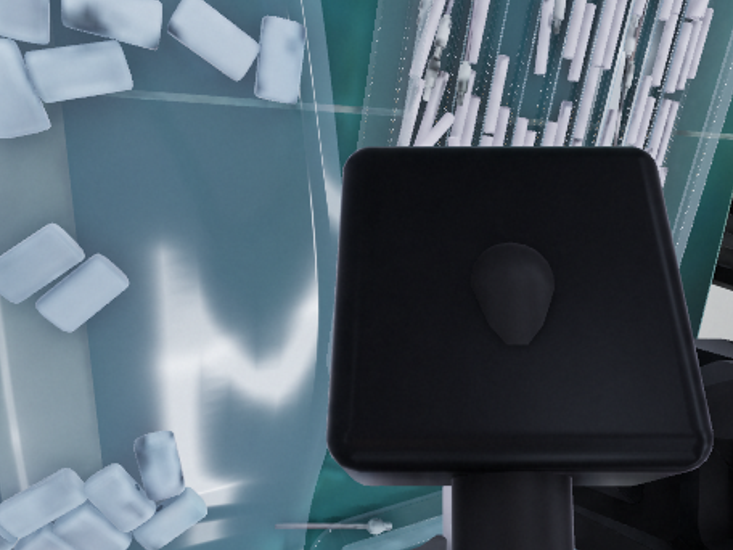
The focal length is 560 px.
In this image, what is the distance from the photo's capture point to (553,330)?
0.061 meters

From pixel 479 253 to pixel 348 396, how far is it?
22mm

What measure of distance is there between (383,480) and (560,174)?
43mm

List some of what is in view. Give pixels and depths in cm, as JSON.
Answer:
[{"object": "clear parts tray", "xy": [508, 5], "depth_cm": 28.3}, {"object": "loose tube", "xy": [568, 53], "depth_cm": 29.6}]

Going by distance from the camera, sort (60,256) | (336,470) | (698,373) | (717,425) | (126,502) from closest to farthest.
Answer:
(698,373)
(717,425)
(60,256)
(126,502)
(336,470)

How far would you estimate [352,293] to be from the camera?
6.5 centimetres

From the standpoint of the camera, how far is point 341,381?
0.061 meters

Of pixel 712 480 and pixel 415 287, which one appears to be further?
pixel 712 480

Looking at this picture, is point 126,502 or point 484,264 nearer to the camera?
point 484,264

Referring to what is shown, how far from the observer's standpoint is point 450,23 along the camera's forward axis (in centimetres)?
26.8

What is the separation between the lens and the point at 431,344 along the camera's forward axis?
61 mm

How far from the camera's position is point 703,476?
0.139 metres

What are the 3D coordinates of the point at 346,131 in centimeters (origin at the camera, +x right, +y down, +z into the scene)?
(-0.9, -6.9, 27.6)

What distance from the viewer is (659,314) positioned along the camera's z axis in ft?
0.198

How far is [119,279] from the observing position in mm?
249

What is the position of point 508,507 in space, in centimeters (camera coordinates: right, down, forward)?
(1.5, 2.4, 5.7)

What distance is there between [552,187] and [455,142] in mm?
222

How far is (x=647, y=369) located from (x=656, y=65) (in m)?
0.323
